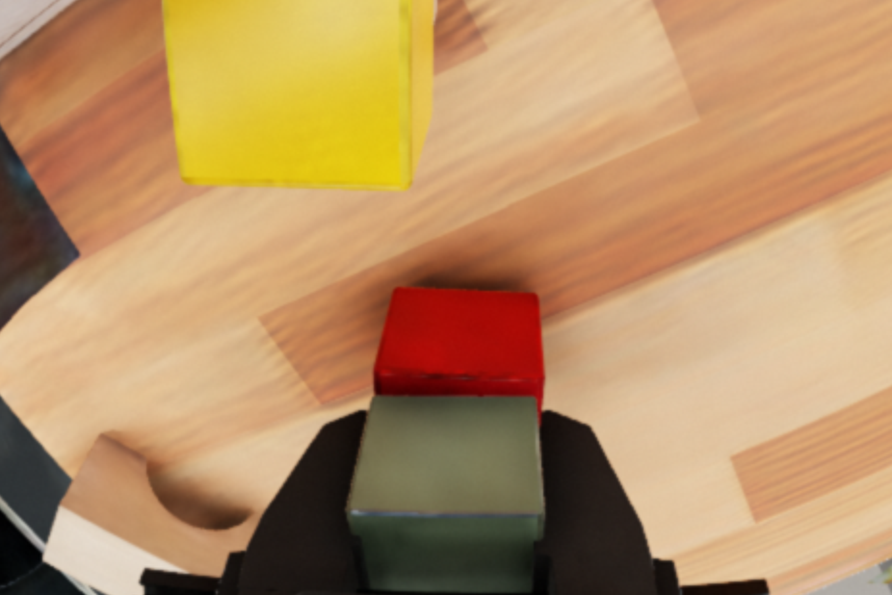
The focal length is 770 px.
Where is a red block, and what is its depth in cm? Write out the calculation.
Position in the image: (511, 353)
Endpoints: (379, 343), (543, 359)
Apparent span = sqrt((543 - 379)**2 + (359 - 343)**2) = 165 px
Actual span ~ 3.0 cm
Depth = focal length * actual span / apparent span = 770 * 3.0 / 165 = 14.0 cm
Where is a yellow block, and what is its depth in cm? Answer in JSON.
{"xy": [288, 24], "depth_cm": 7.9}
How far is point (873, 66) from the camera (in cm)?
14.1
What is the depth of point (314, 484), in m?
0.119
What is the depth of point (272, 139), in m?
0.085
